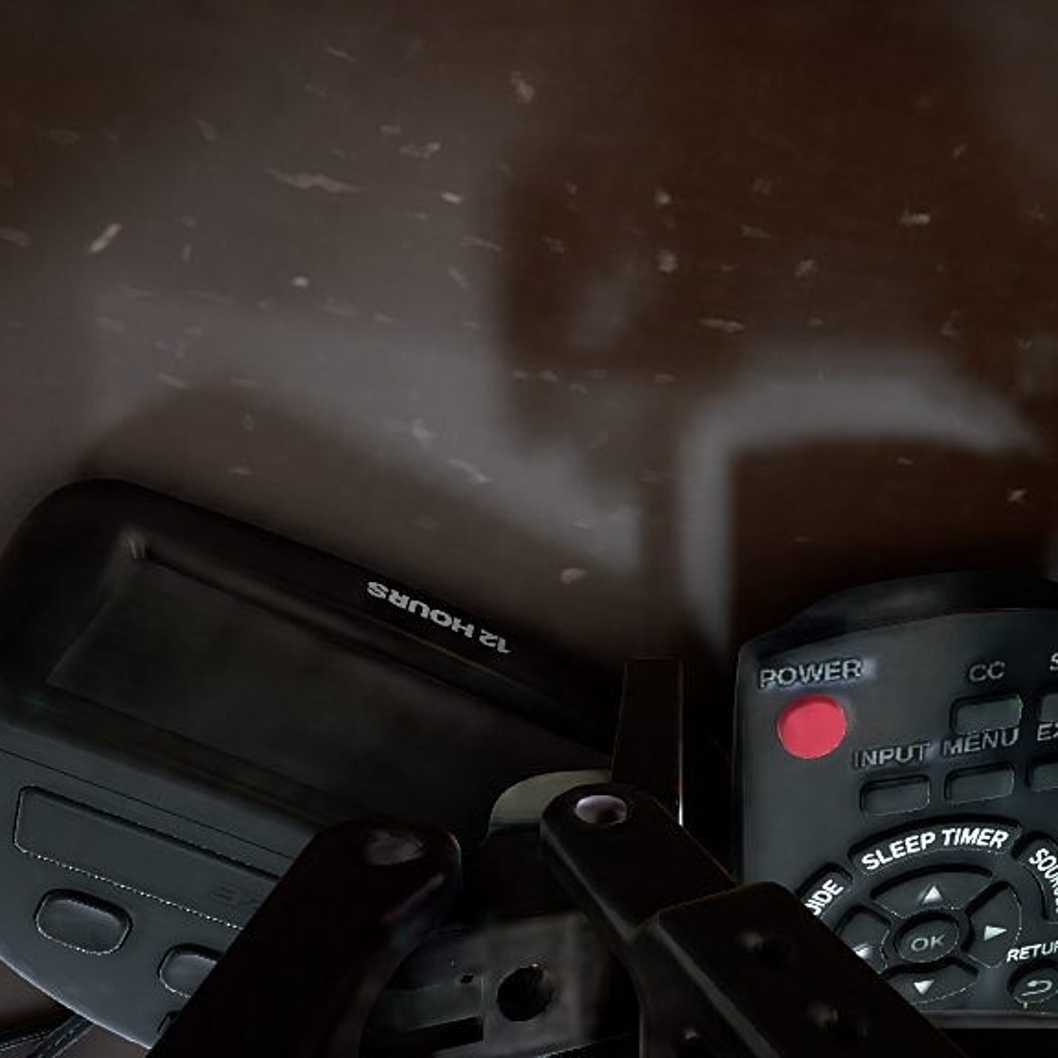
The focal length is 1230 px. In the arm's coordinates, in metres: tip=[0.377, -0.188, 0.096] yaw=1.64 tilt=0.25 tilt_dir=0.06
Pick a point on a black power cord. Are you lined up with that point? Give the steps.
Black power cord: pixel (54, 1033)
Where the gripper would land: (905, 669)
Gap right in the picture ≈ -0.136 m
Gap up in the picture ≈ -0.075 m
Picture right, in the arm's axes = (cos(yaw), sin(yaw)) = (cos(1.64), sin(1.64)) = (-0.069, 0.998)
Picture up, in the arm's axes = (-sin(yaw), cos(yaw)) = (-0.998, -0.069)
Move = gap right × picture right + gap up × picture up = -0.136 × (-0.069, 0.998) + (-0.075) × (-0.998, -0.069) = (0.084, -0.131) m
Goal = tip + move = (0.377, -0.188) + (0.084, -0.131) = (0.461, -0.319) m
Length of the move = √(0.084² + (-0.131)²) = 0.156 m
Lined up (within 0.02 m)? 0.156 ≥ 0.02, so no
